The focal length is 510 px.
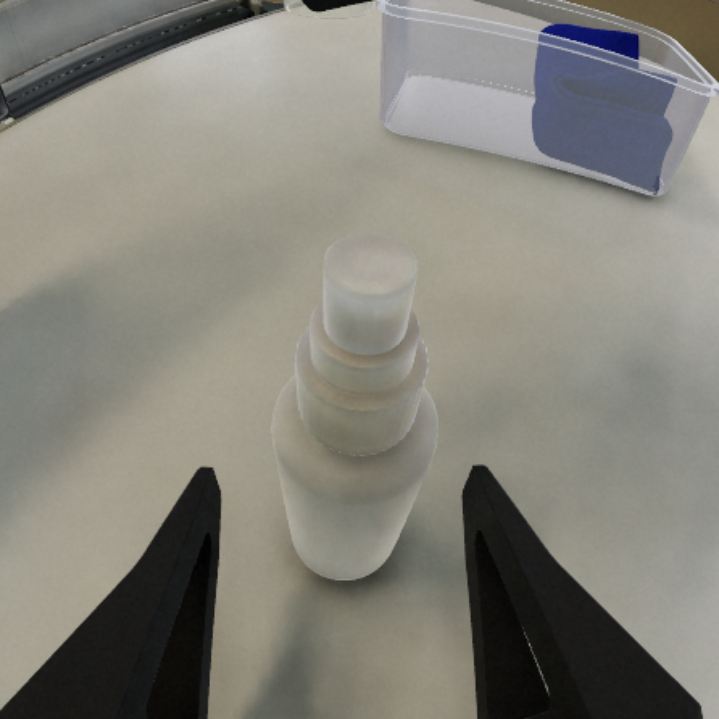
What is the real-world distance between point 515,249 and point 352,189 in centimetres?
10.2

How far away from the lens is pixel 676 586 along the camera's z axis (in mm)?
157

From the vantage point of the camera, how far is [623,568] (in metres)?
0.162

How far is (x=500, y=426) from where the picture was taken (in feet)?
0.650

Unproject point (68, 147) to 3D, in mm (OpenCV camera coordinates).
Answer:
(-223, -162, 322)

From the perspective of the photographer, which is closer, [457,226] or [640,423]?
[640,423]

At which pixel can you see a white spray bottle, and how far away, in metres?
(373, 382), 0.080 metres

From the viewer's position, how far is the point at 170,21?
0.543 m

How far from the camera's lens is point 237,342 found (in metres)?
0.216

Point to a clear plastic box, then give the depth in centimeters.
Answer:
(527, 78), 27.1 centimeters

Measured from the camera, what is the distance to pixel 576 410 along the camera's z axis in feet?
0.670

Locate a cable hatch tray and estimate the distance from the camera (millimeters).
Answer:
(20, 107), 465 millimeters

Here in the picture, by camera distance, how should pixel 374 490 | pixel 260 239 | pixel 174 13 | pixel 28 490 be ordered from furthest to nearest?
pixel 174 13, pixel 260 239, pixel 28 490, pixel 374 490

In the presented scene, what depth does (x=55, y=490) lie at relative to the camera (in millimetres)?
167

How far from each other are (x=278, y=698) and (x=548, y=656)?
10.1 cm

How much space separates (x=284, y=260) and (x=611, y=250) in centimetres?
19.0

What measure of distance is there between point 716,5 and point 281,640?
32.09 inches

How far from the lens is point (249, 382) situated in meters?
0.204

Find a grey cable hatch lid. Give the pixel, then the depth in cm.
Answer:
(20,49), 40.9 cm

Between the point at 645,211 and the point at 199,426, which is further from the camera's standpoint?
the point at 645,211

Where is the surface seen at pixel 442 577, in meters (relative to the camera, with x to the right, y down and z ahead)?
(0.029, 0.074, 0.161)
